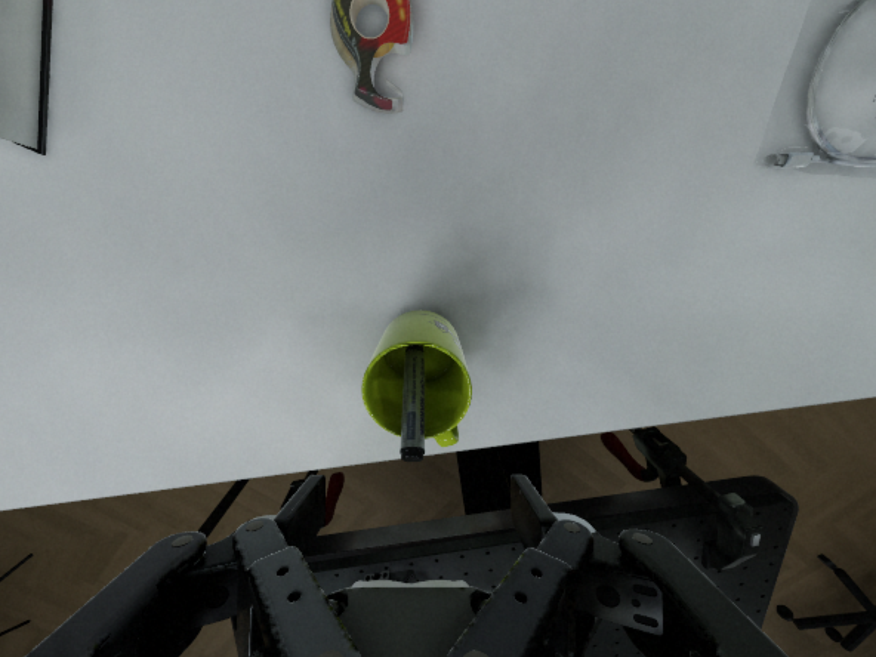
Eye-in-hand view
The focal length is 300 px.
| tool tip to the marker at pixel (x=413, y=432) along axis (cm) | 7.2 |
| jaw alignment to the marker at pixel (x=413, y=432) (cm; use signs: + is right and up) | -0.6, 0.3 |
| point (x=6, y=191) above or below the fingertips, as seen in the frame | above |
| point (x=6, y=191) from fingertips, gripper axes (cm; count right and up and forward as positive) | -37.5, 20.6, 11.2 |
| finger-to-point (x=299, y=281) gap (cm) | 22.7 |
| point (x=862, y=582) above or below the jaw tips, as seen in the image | below |
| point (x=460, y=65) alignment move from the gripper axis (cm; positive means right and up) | 3.1, 29.3 |
